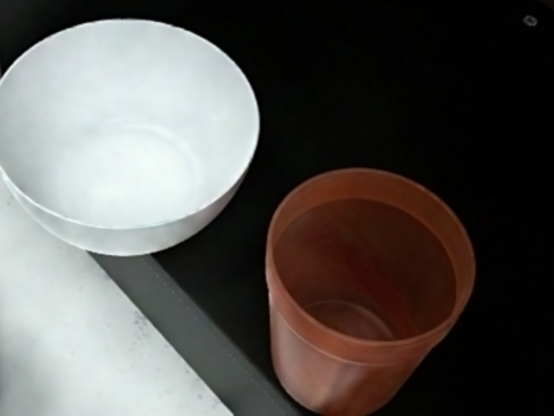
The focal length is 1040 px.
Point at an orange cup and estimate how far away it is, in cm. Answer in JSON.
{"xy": [357, 312], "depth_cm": 45.0}
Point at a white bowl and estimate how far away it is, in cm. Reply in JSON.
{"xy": [135, 180], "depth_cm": 48.4}
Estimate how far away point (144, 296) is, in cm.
52.0
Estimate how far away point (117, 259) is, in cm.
52.3
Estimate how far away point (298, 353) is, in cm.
38.5
